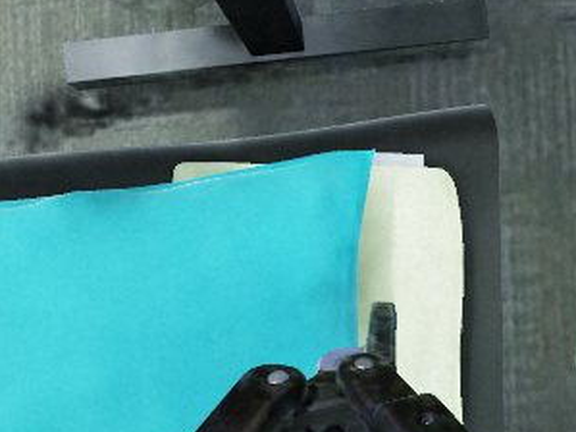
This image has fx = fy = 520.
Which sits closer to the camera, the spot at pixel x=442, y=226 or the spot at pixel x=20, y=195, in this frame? The spot at pixel x=442, y=226.
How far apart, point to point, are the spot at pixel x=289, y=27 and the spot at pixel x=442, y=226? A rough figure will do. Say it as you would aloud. Forty-five centimetres.
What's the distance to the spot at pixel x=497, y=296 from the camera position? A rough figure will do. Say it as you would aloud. Thirty-five centimetres.
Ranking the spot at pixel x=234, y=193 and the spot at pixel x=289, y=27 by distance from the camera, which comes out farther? The spot at pixel x=289, y=27.
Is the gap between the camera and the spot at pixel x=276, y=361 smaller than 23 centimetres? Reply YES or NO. NO.
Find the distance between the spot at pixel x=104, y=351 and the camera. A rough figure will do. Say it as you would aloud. Twenty-nine centimetres.
